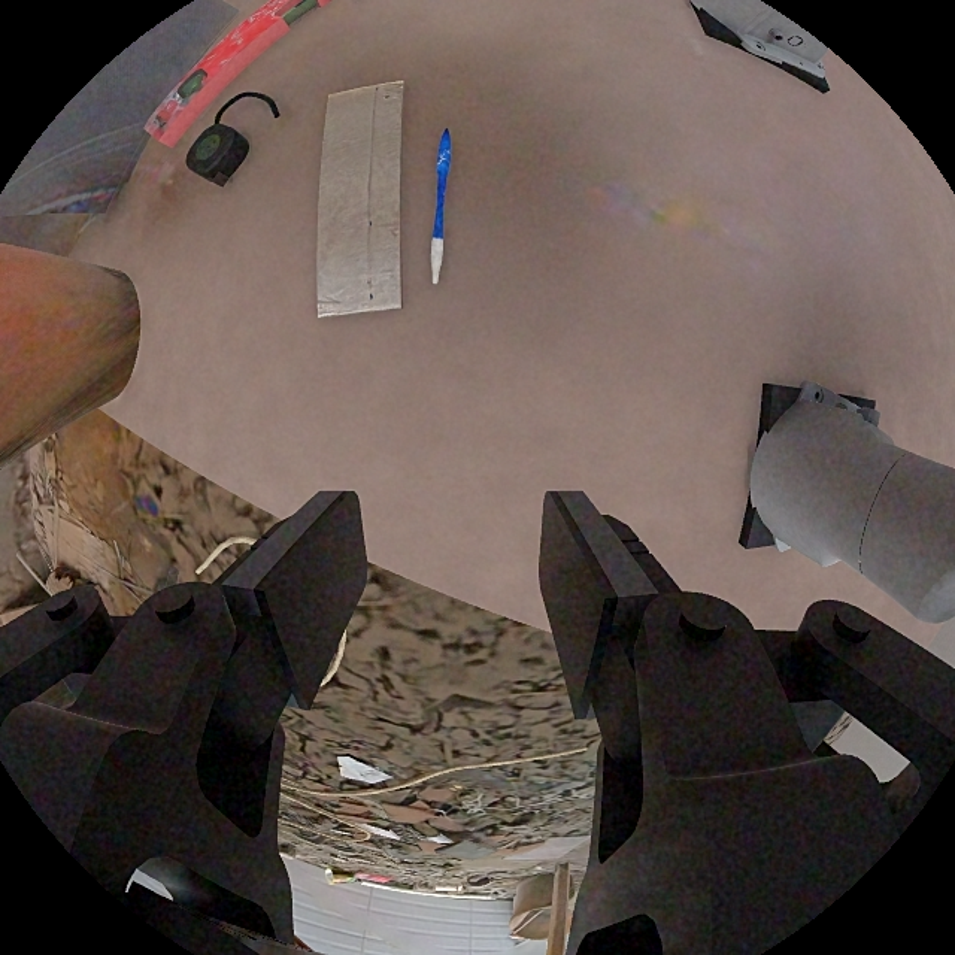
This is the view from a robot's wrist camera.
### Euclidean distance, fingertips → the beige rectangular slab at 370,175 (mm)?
Approximately 322mm

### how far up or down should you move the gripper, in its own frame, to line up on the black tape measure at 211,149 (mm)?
261mm up

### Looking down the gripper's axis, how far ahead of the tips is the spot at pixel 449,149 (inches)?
Approximately 9.5in

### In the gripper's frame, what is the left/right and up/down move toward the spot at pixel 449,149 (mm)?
17mm left and 217mm up

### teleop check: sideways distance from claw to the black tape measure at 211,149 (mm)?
241mm left

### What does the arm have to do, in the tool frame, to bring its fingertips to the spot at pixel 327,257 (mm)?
117mm left, 124mm up and 240mm forward

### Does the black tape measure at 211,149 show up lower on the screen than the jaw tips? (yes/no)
No

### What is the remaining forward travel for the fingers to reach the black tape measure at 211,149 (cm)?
Approximately 21.8cm

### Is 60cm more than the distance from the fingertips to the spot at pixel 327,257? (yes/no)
Yes

